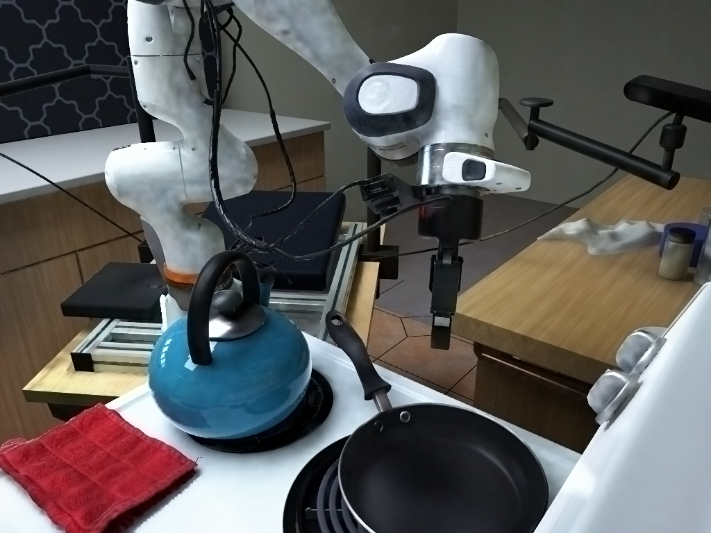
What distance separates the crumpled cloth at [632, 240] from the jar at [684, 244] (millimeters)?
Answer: 174
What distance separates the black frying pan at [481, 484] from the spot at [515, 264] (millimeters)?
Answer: 614
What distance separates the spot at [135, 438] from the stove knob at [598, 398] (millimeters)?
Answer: 503
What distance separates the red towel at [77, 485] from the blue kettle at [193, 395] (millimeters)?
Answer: 148
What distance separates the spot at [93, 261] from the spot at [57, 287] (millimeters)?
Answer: 126
